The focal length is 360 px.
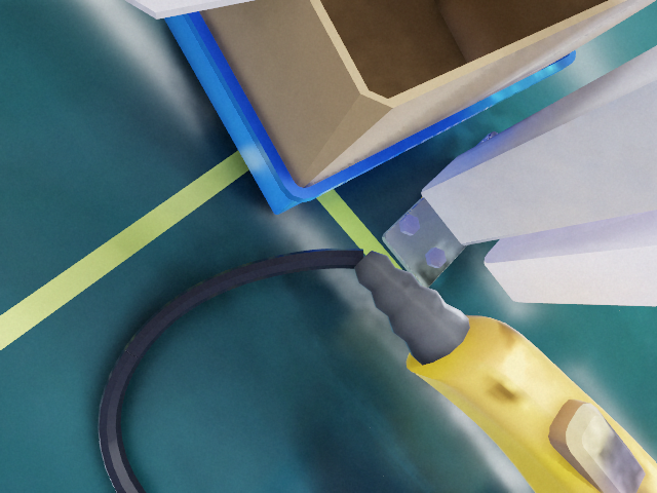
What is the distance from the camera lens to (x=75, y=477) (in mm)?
146

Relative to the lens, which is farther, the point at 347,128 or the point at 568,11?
the point at 568,11

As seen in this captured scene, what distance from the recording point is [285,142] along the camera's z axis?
0.120 m

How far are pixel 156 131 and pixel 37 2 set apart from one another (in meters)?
0.075

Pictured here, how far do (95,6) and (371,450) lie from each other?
254mm

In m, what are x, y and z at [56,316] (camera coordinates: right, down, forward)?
(-0.113, 0.029, 0.151)

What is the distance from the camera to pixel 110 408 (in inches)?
5.65

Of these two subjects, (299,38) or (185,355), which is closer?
(299,38)

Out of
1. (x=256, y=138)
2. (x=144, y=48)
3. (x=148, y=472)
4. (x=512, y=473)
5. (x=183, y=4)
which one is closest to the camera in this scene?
(x=183, y=4)

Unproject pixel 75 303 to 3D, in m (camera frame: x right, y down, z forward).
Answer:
(-0.107, 0.024, 0.153)

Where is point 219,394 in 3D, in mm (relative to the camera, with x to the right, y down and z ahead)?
(-50, 68, 166)

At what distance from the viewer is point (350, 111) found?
0.076 m

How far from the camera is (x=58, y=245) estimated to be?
154 mm

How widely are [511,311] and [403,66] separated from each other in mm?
161

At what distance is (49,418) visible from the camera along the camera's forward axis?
146 mm

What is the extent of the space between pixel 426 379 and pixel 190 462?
0.110 metres

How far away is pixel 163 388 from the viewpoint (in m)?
0.159

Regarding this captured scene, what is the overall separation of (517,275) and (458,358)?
6.4 centimetres

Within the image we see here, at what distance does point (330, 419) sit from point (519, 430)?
0.089m

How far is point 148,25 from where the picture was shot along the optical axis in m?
0.176

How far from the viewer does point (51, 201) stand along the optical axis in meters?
0.155

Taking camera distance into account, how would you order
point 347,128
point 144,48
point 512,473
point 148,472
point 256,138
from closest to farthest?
point 347,128 → point 256,138 → point 148,472 → point 144,48 → point 512,473

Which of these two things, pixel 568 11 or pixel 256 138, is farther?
pixel 568 11
